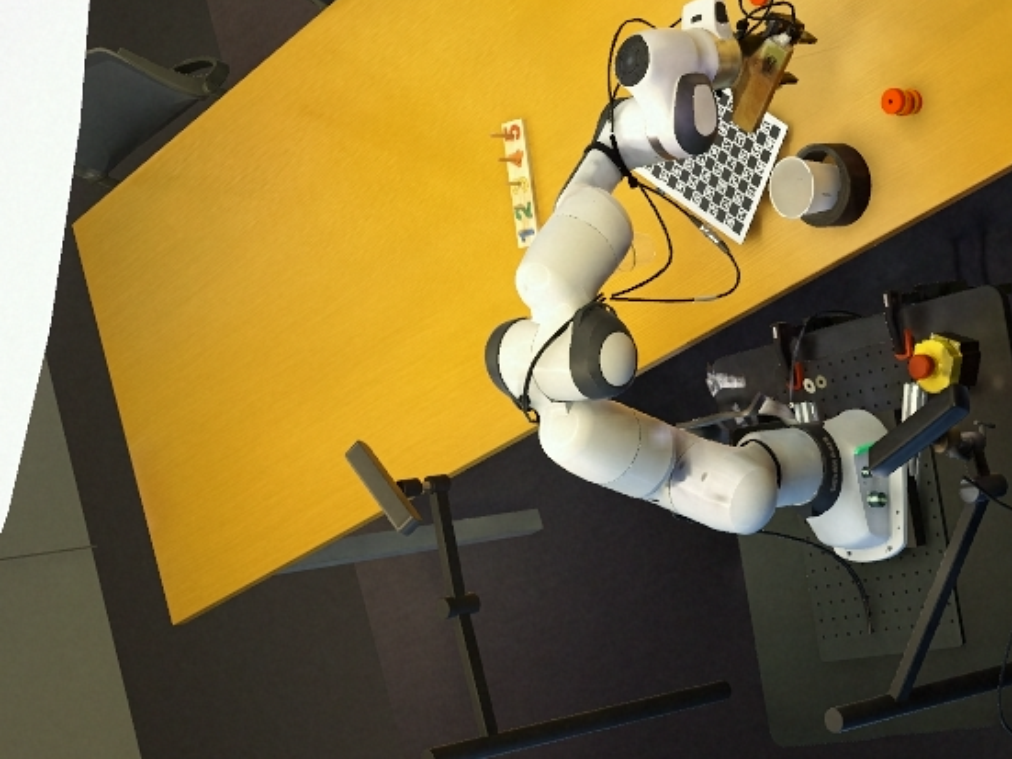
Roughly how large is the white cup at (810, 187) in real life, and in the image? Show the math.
Real size ~ 10.3 cm
Endpoints: (770, 187), (840, 187)
Apparent size = 840 - 770 = 70 px
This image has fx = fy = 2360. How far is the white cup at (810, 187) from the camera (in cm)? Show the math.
Depth = focal length * real size / apparent size = 2360 * 10.3 / 70 = 347.3 cm
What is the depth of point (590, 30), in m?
3.87
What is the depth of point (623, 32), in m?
3.82
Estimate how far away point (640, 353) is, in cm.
383.2
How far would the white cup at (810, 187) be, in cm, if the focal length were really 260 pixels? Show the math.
Depth = focal length * real size / apparent size = 260 * 10.3 / 70 = 38.3 cm
